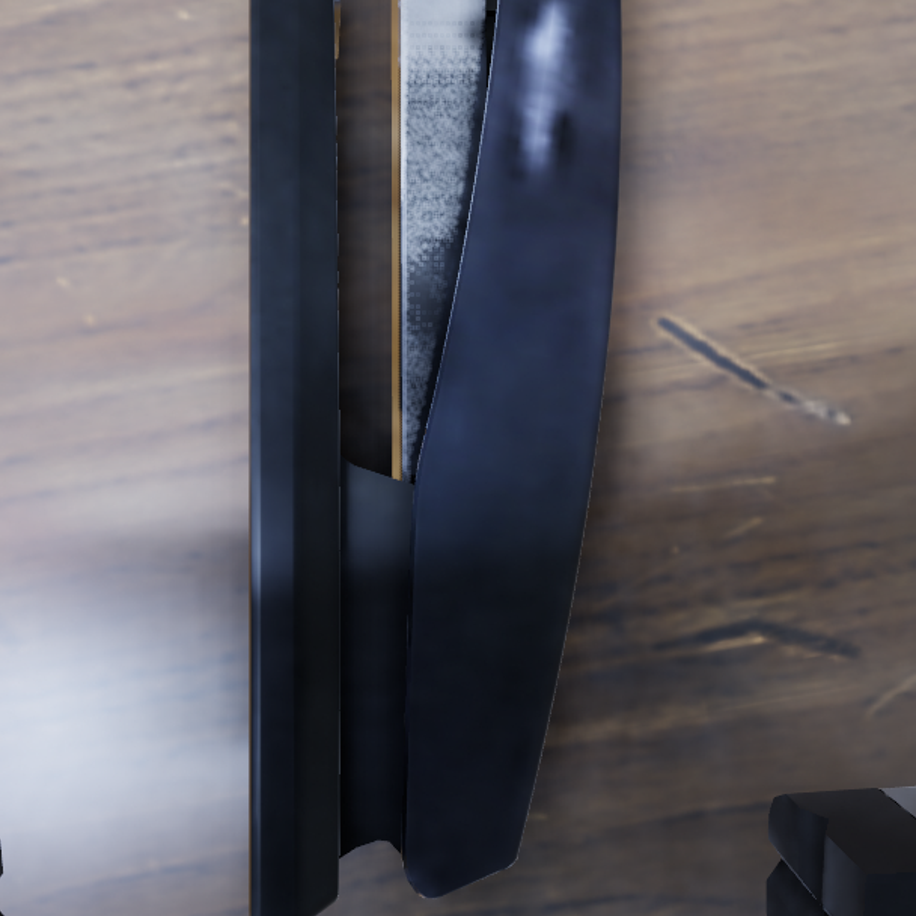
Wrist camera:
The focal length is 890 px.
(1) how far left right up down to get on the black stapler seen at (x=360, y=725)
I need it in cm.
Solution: 0.4 to the left, then 0.1 up
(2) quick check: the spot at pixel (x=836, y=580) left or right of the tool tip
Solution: right
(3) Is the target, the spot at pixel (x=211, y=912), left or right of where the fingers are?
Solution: left
